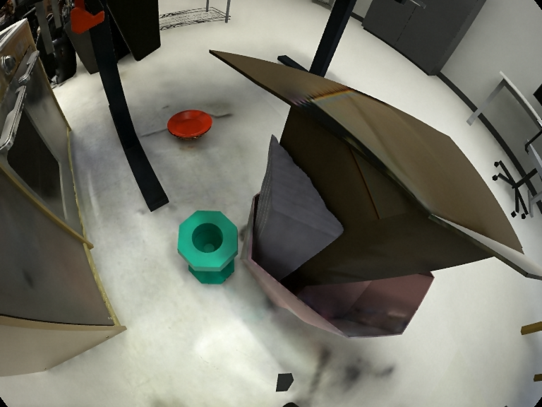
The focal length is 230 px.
### Please determine how far apart the packing carton at pixel (451, 215) and the green stand at pixel (200, 242) are.
a) 193.1 cm
b) 95.4 cm
c) 47.2 cm
c) 47.2 cm

### Please determine how far apart the spot at pixel (292, 244) and the dark grey sheet at pixel (291, 201) are.
a) 9.4 cm
b) 5.4 cm
a) 9.4 cm

### Please determine how far apart the red plate at pixel (182, 120) and the spot at pixel (480, 220) are.
a) 167.0 cm
b) 30.2 cm
c) 94.5 cm
d) 53.5 cm
c) 94.5 cm

### Please determine how far apart the spot at pixel (249, 169) and the spot at pixel (276, 49) are.
a) 185.2 cm
b) 111.7 cm
c) 67.3 cm
d) 307.2 cm
b) 111.7 cm

### Please determine how far apart the spot at pixel (338, 12) and the spot at pixel (252, 88) are.
a) 115.4 cm
b) 58.6 cm
b) 58.6 cm

### Could you estimate how far the dark grey sheet at pixel (291, 201) is from the camera?
a) 28.5 cm
b) 57.7 cm
c) 14.1 cm
d) 7.0 cm
a) 28.5 cm

### How far is the spot at pixel (440, 275) from me, looking through this camera?
a) 125.1 cm
b) 46.1 cm
c) 27.9 cm
d) 75.9 cm
d) 75.9 cm

